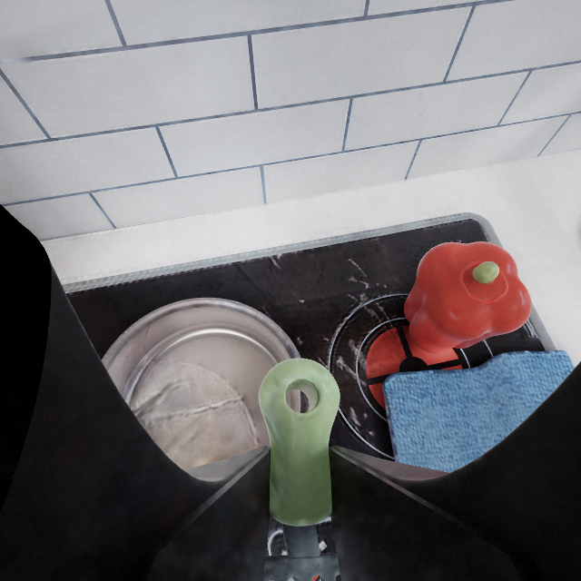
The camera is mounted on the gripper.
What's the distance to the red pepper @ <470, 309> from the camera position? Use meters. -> around 0.16 meters
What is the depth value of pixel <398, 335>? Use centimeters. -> around 21 centimeters
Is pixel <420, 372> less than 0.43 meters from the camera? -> yes
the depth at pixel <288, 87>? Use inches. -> around 7 inches
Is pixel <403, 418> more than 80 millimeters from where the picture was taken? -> yes
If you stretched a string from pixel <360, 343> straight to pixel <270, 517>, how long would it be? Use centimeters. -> around 10 centimeters
